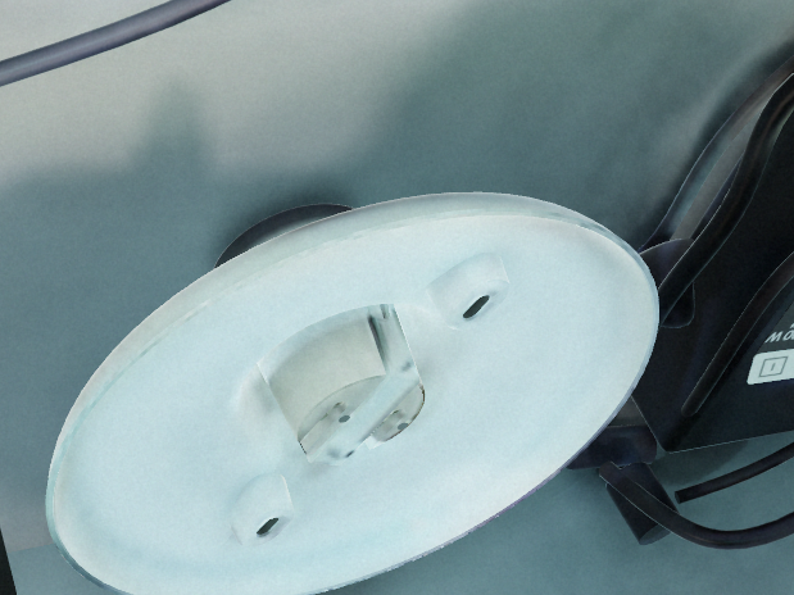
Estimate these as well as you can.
Question: How far ahead of your fingertips is the white light fixture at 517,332, counting only the way the gripper faces (centimeters)? Leave out the unit.
Answer: 18.7

Question: Work out how far the gripper fingertips are from the black power adapter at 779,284. [centimeters] Leave out the unit.
Answer: 26.9

Question: Can you tell me the distance from the gripper's fingers to pixel 449,250 (centimeters)? Leave out the unit.
Answer: 18.8

Question: how far ahead of the gripper tips is pixel 321,39 along its axis
[centimeters] Leave out the unit.
Answer: 19.2

Question: Looking at the gripper, is pixel 321,39 off to its left or its right?
Answer: left

